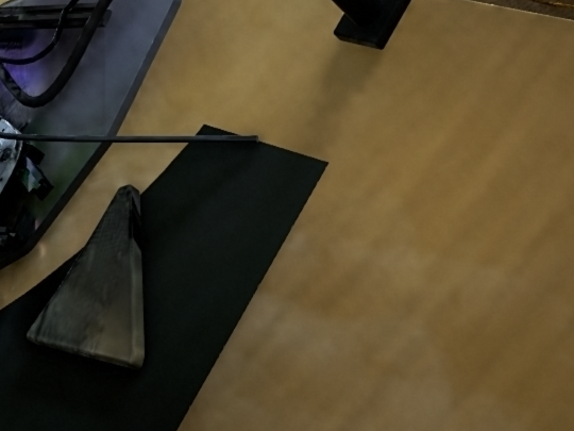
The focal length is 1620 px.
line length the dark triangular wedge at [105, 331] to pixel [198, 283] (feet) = 0.3
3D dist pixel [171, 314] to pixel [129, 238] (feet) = 0.3
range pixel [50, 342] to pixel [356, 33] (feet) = 1.4
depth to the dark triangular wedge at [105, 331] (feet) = 5.0
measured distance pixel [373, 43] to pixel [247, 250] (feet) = 0.7
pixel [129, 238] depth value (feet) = 5.2
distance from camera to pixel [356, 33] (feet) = 5.0
